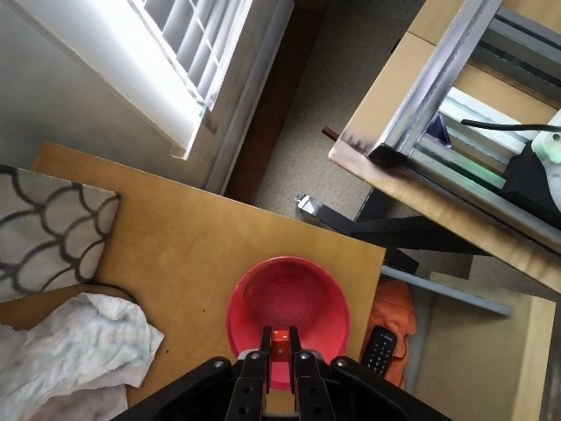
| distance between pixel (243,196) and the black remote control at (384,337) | 81 cm |
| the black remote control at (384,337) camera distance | 40 cm |
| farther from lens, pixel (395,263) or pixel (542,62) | pixel (395,263) |
